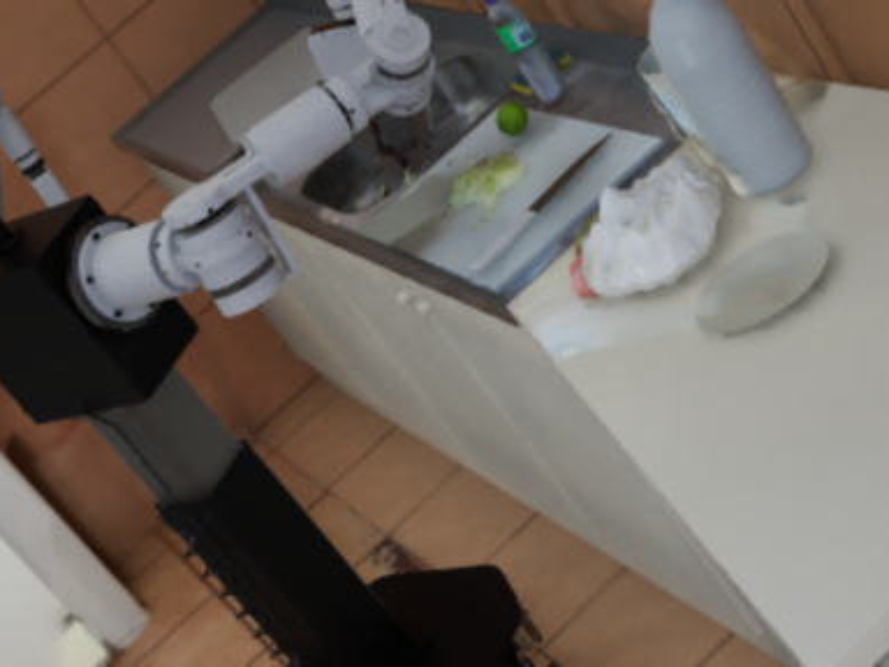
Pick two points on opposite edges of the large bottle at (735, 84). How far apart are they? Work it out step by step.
True span ≈ 11.6 cm
Opposite edges: (687, 113), (766, 66)
Apparent span = √((766 − 687)² + (113 − 66)²) = 92 px
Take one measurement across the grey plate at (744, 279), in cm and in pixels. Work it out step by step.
True span ≈ 18.8 cm
Opposite edges: (699, 324), (826, 239)
Apparent span = √((826 − 699)² + (324 − 239)²) = 153 px
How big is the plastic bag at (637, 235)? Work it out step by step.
True span ≈ 22.9 cm
Opposite edges: (569, 267), (719, 197)
Apparent span = √((719 − 569)² + (267 − 197)²) = 166 px
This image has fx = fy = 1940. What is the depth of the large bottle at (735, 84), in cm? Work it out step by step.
Distance = focal length × true span ÷ apparent span = 1940 × 11.6 ÷ 92 = 244.6 cm
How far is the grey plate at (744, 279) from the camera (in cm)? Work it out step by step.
Distance = focal length × true span ÷ apparent span = 1940 × 18.8 ÷ 153 = 238.4 cm
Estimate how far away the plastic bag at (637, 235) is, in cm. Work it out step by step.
Distance = focal length × true span ÷ apparent span = 1940 × 22.9 ÷ 166 = 267.6 cm
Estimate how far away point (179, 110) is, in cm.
458.9
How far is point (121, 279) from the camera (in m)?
2.814
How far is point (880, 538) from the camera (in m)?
1.957
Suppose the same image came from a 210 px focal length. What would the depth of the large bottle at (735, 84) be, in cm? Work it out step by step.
Distance = focal length × true span ÷ apparent span = 210 × 11.6 ÷ 92 = 26.5 cm
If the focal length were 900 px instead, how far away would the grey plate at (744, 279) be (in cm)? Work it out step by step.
Distance = focal length × true span ÷ apparent span = 900 × 18.8 ÷ 153 = 110.6 cm
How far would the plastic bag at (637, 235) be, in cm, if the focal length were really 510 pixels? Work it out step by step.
Distance = focal length × true span ÷ apparent span = 510 × 22.9 ÷ 166 = 70.4 cm
